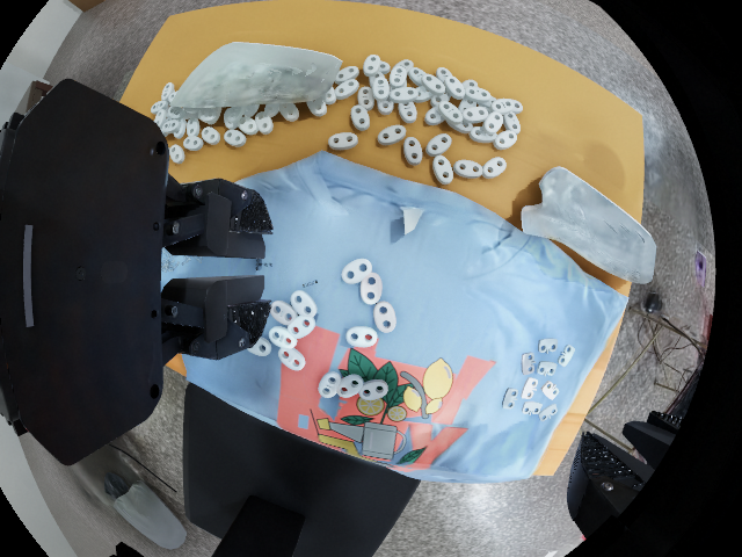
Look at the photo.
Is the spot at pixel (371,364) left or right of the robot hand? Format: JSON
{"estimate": "right"}

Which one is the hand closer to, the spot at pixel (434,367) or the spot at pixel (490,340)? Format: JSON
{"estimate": "spot at pixel (434,367)"}

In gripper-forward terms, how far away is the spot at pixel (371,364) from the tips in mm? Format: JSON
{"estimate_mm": 23}

